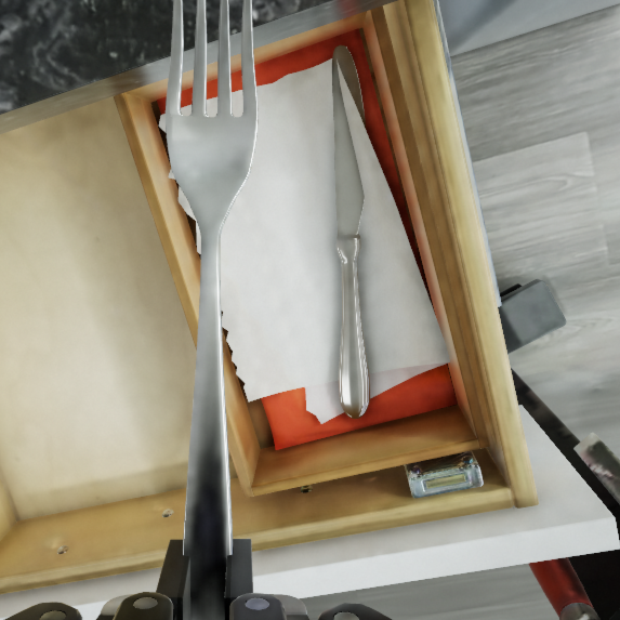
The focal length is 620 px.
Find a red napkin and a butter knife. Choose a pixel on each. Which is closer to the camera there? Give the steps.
Red napkin: pixel (282, 423), depth ≈ 42.6 cm
Butter knife: pixel (350, 186), depth ≈ 37.9 cm
Compare the depths: 37.9 < 42.6
Closer to the camera: butter knife
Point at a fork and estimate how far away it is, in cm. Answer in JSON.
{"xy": [220, 159], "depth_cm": 18.0}
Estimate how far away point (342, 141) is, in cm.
37.4
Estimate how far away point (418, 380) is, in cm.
40.7
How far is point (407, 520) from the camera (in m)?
0.356
